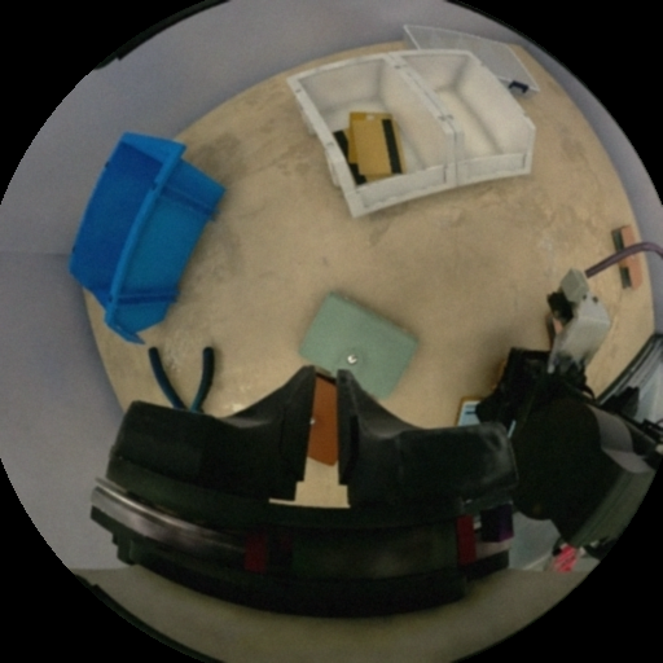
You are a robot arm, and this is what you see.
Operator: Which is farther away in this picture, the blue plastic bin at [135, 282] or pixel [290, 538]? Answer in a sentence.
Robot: As for the blue plastic bin at [135, 282] and pixel [290, 538], the farther away is the blue plastic bin at [135, 282].
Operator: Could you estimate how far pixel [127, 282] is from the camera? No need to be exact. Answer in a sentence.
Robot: The scene depth at pixel [127, 282] is 20 centimeters.
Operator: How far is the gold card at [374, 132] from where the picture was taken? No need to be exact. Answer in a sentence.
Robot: The gold card at [374, 132] has a depth from the camera of 22 centimeters.
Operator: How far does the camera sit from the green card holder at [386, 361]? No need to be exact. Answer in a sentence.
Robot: In this image, the depth of the green card holder at [386, 361] is roughly 24 centimeters.
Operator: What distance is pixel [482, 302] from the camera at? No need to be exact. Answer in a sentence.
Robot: Looking through the camera, pixel [482, 302] is about 24 centimeters away.
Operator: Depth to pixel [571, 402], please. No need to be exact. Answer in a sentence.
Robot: Pixel [571, 402] sits 7 centimeters from the camera.
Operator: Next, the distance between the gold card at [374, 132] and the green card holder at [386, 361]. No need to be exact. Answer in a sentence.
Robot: As the crow flies, the gold card at [374, 132] to the green card holder at [386, 361] is 27 centimeters.
